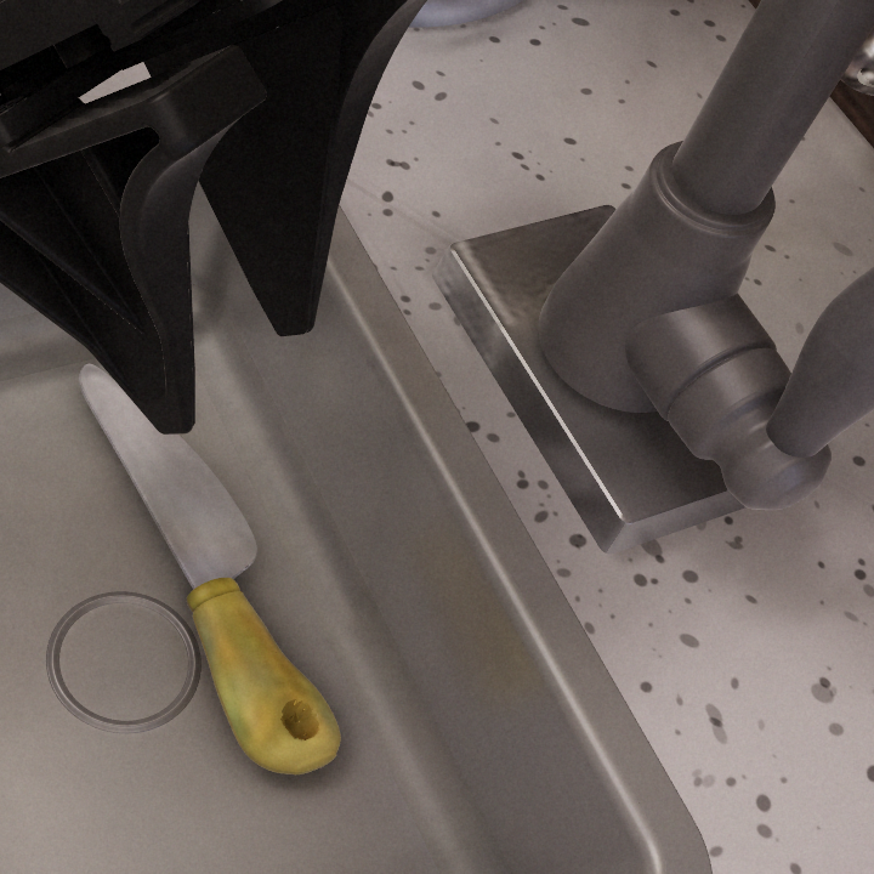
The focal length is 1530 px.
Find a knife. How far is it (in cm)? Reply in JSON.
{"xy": [181, 500], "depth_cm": 43.3}
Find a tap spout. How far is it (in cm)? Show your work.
Pixel: (792, 77)
Edges: (728, 60), (816, 116)
Apparent span = √((816 − 728)² + (116 − 60)²) = 104 px
True span ≈ 2.1 cm
Distance = focal length × true span ÷ apparent span = 1530 × 2.1 ÷ 104 = 30.9 cm
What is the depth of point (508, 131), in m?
0.447
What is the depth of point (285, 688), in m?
0.395
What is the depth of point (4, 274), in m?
0.331
